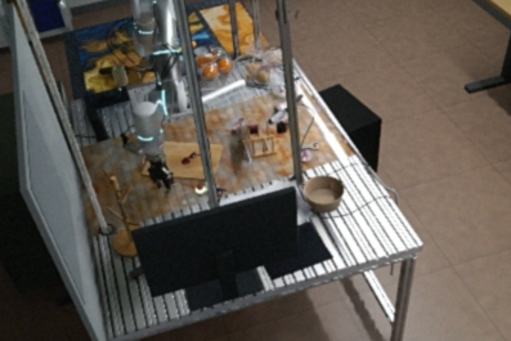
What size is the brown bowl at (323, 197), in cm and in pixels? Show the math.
Real size ≈ 15.6 cm
Edges: (305, 194), (343, 194)
Apparent size = 343 − 305 = 38 px
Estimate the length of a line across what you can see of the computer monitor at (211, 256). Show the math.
Real size ≈ 53.9 cm
Edges: (144, 275), (298, 233)
Apparent size = √((298 − 144)² + (275 − 233)²) = 160 px
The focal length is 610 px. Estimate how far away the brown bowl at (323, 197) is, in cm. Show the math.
Depth = focal length × real size ÷ apparent size = 610 × 15.6 ÷ 38 = 250.4 cm
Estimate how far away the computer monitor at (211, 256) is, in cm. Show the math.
Depth = focal length × real size ÷ apparent size = 610 × 53.9 ÷ 160 = 205.5 cm
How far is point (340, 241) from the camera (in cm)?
235.5
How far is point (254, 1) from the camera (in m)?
3.021
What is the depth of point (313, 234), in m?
2.388
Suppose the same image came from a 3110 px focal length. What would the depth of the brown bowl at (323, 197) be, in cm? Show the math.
Depth = focal length × real size ÷ apparent size = 3110 × 15.6 ÷ 38 = 1276.7 cm
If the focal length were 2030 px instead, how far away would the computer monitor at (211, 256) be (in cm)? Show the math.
Depth = focal length × real size ÷ apparent size = 2030 × 53.9 ÷ 160 = 683.9 cm
